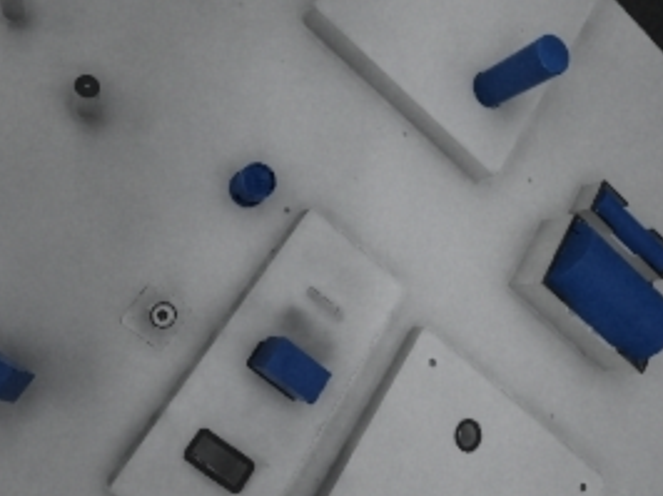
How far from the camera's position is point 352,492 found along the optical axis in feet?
0.67

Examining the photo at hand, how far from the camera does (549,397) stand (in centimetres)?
26.0

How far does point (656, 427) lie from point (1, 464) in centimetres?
28.3

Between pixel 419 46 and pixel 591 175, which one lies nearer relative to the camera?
pixel 419 46

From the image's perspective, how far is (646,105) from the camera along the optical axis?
0.32 m

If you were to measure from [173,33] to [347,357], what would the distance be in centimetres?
13.8

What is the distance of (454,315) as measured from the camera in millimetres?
243

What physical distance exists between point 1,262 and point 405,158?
0.16 m

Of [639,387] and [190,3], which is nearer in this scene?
[190,3]

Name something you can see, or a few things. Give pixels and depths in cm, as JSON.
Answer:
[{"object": "blue stepped cylinder", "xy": [252, 190], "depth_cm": 19.6}, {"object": "large blue cylinder", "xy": [626, 325], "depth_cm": 24.6}, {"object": "blue peg", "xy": [494, 78], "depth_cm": 23.5}]

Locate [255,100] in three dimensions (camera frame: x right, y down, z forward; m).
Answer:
(-0.031, -0.058, 0.216)

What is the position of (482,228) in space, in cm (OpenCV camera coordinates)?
(6.6, -1.0, 25.6)

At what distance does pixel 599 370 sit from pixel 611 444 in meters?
0.03

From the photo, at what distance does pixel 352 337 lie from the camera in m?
0.21

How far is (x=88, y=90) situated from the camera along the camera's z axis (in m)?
0.17

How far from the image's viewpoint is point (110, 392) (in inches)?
7.12

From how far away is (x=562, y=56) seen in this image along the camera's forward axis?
0.717 feet

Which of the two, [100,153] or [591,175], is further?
[591,175]
